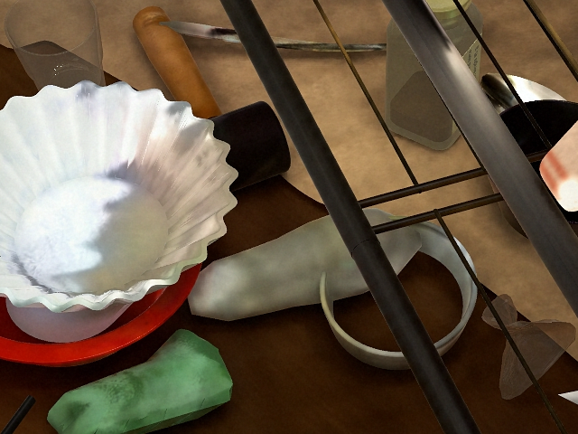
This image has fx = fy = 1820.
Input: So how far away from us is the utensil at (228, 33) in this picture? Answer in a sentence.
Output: Along the camera's viewing axis, the utensil at (228, 33) is 42.5 inches out.
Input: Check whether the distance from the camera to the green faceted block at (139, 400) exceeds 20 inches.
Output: Yes.
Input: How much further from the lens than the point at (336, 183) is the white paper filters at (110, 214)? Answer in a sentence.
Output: Behind the point at (336, 183), at a greater camera distance, sits the white paper filters at (110, 214), by 5.2 inches.
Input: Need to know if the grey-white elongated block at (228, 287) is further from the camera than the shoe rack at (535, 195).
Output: Yes.
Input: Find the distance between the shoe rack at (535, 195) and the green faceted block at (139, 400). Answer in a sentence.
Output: The estimated distance from the green faceted block at (139, 400) to the shoe rack at (535, 195) is 14.2 inches.
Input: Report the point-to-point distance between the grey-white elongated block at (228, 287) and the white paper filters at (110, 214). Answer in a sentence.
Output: The distance separating the grey-white elongated block at (228, 287) and the white paper filters at (110, 214) is roughly 3.0 inches.
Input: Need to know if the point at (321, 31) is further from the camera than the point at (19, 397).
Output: Yes.
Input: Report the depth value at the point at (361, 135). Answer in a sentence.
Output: The point at (361, 135) is at a depth of 41.2 inches.
